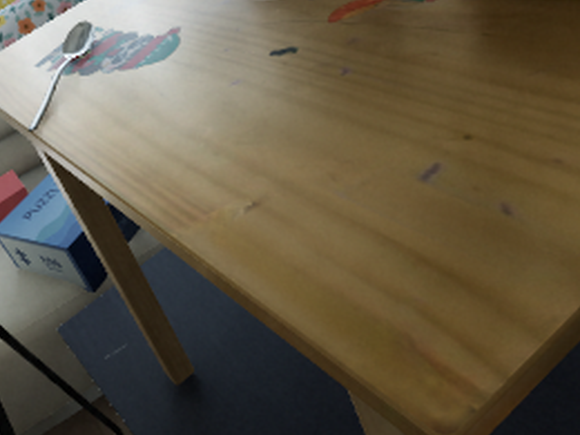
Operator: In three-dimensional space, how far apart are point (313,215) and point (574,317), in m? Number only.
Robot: 0.114
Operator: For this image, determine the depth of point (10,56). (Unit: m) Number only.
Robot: 0.602
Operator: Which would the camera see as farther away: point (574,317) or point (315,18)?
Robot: point (315,18)
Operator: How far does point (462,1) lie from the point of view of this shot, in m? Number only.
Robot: 0.435
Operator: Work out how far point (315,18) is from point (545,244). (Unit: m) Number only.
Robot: 0.269
